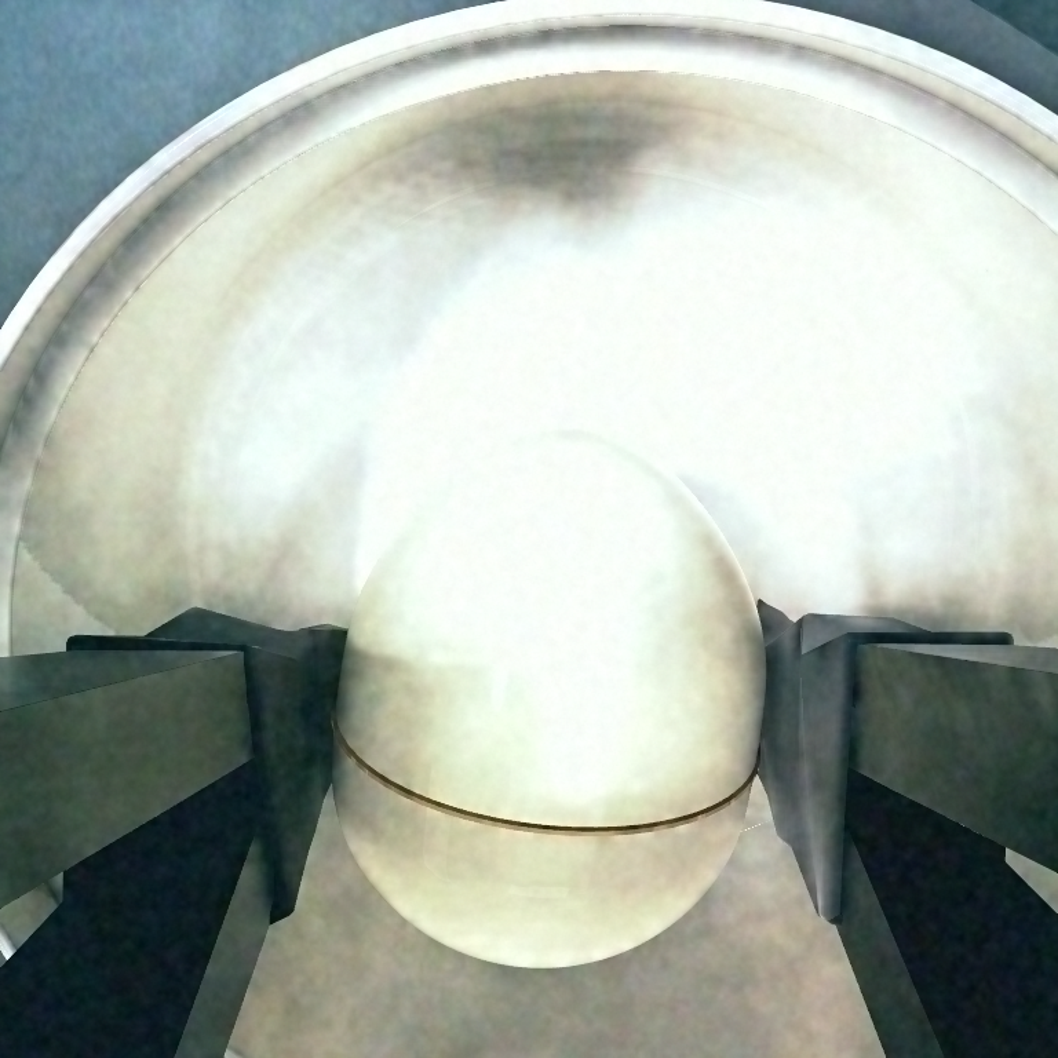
Can I get the width of the toy egg @ (630, 692)?
A) 6.0 cm
B) 3.5 cm

B

